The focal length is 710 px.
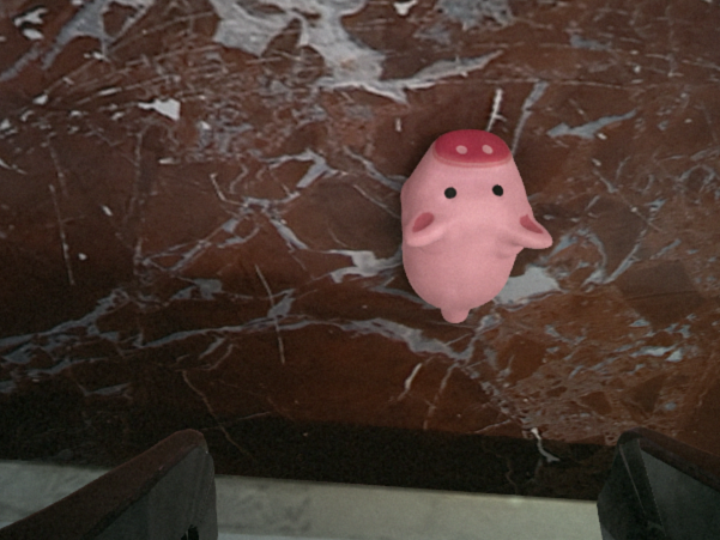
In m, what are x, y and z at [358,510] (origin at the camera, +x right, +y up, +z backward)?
(0.000, -0.064, -0.190)

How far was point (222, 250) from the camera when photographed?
0.661 ft

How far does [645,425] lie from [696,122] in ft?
0.45

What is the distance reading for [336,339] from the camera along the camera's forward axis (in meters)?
0.23

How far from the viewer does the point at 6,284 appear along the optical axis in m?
0.20

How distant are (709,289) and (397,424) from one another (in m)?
0.12

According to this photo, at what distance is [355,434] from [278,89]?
14.3 centimetres

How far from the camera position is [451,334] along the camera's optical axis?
0.23 m

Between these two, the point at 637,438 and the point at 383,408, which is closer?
the point at 637,438

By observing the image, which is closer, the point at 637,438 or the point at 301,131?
the point at 637,438

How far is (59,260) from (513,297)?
0.445ft

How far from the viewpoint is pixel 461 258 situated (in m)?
0.17

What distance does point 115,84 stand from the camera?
16.5 cm

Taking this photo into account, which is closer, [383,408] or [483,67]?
[483,67]

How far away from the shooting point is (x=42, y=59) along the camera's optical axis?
16.0 centimetres

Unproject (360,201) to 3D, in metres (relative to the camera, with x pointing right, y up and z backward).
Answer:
(0.000, 0.019, -0.194)

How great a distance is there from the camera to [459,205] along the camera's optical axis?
0.17 meters
